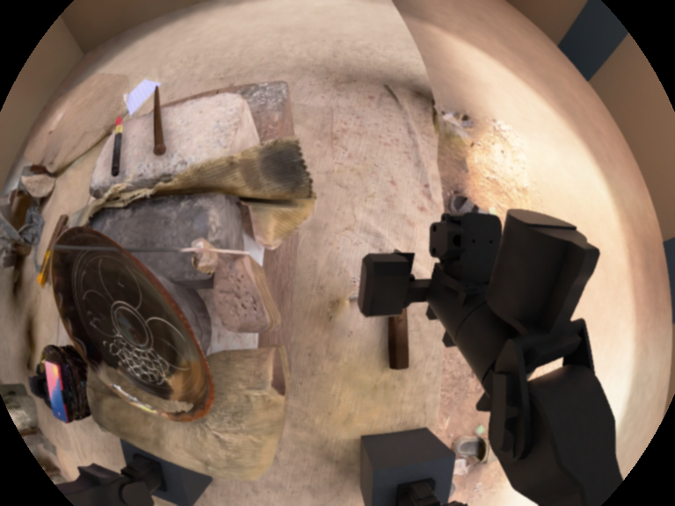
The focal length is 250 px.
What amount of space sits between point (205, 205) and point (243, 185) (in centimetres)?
3.7

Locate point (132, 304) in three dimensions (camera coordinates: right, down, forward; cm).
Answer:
(-17.2, 4.3, 15.9)

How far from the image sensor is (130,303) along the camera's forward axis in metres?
0.159

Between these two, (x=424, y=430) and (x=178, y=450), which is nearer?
(x=178, y=450)

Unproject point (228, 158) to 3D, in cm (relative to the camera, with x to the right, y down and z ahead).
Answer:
(-8.7, -7.5, 17.8)

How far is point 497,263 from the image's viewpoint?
0.450 ft

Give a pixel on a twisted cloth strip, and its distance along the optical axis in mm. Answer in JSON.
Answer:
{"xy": [246, 172], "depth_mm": 190}

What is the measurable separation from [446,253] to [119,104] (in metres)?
1.301

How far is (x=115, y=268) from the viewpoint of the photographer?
14.6 cm

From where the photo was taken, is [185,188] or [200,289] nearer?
[185,188]

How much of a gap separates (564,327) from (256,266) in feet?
0.747

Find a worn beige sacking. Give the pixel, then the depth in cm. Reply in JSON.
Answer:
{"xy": [259, 388], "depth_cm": 19.4}

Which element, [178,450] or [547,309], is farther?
[178,450]

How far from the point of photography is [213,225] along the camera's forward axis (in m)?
0.185

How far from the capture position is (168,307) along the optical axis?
154 mm

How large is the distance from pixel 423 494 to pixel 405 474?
0.164ft

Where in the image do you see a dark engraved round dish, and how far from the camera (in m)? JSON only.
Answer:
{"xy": [93, 298], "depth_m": 0.158}

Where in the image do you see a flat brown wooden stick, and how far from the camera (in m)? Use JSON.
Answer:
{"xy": [400, 347], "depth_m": 0.441}

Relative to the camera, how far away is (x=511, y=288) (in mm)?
120

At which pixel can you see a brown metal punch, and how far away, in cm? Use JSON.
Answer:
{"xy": [158, 126], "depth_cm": 18.2}

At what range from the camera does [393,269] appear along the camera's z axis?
217 mm

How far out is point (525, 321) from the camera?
11.5 centimetres
